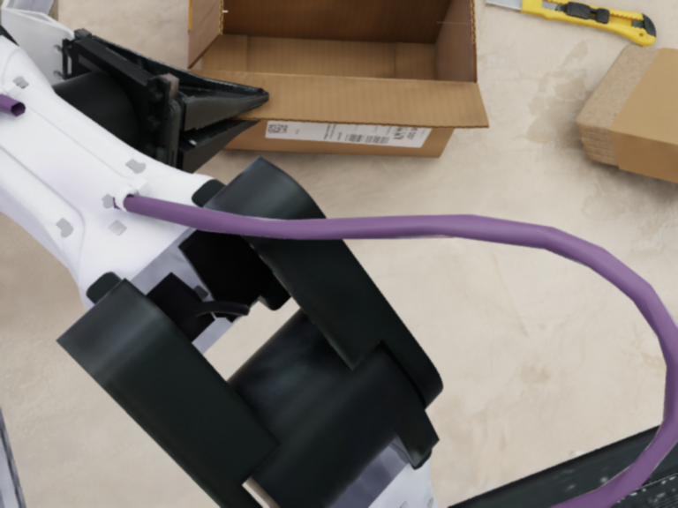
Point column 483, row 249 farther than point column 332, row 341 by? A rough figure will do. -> ~44 cm
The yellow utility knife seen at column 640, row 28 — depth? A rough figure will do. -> ~83 cm
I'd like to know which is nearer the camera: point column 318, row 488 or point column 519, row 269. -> Point column 318, row 488
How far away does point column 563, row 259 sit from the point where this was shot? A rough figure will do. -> ~76 cm
